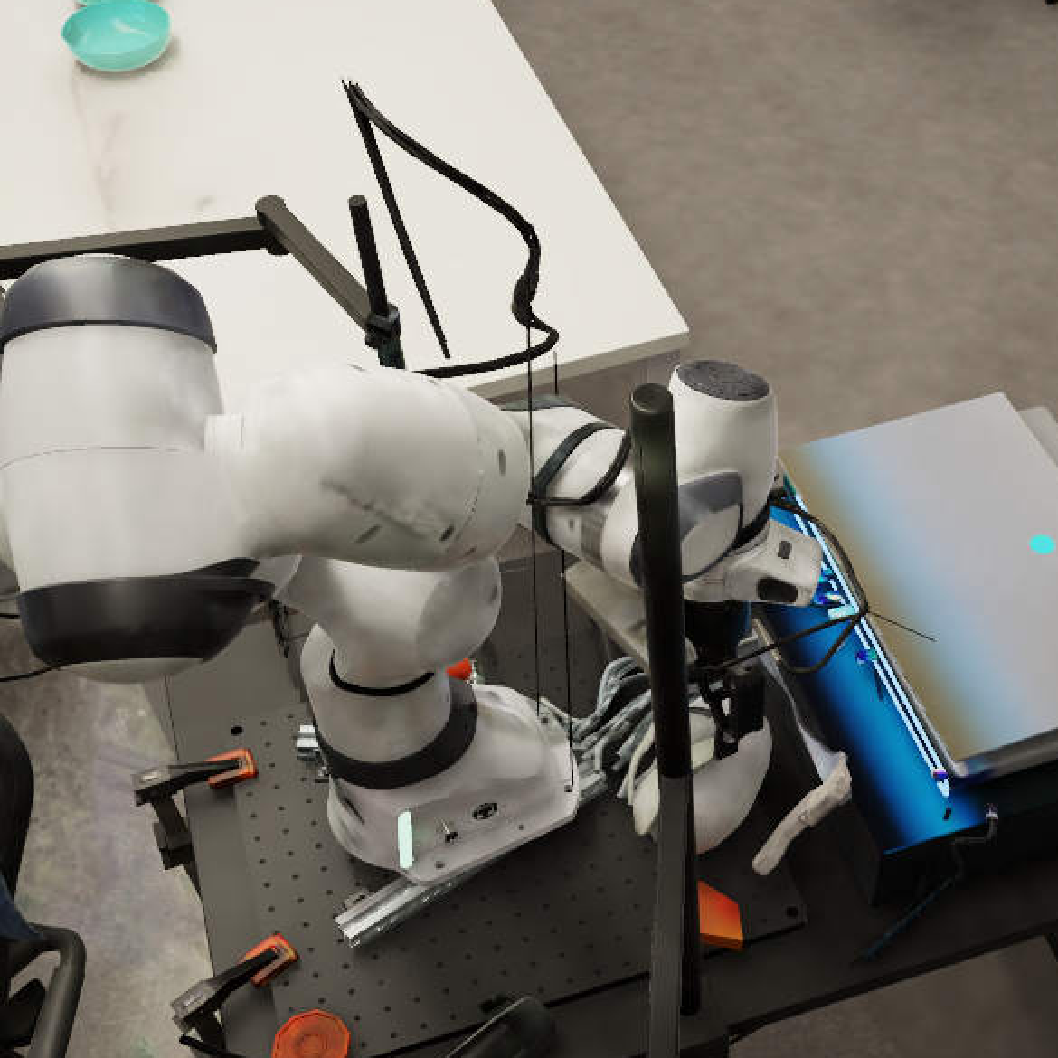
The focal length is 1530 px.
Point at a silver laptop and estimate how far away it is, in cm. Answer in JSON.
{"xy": [999, 498], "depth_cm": 149.0}
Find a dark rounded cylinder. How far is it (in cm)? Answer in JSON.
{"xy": [529, 1037], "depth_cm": 124.7}
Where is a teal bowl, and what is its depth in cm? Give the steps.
Position in the image: (100, 28)
Edge pixels: (61, 34), (171, 34)
Span in pixels = 171 - 61 = 110 px
Actual span ~ 15.8 cm
Depth = focal length * actual span / span in pixels = 1530 * 15.8 / 110 = 219.8 cm
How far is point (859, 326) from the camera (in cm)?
299.5
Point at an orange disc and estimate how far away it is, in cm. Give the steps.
Position in the image: (315, 1048)
Edge pixels: (276, 1033), (348, 1054)
Span in pixels = sqrt((348 - 276)**2 + (1054 - 1033)**2) = 75 px
Actual span ~ 6.4 cm
Depth = focal length * actual span / span in pixels = 1530 * 6.4 / 75 = 130.6 cm
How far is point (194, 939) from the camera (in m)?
2.164
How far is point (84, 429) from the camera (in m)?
0.734
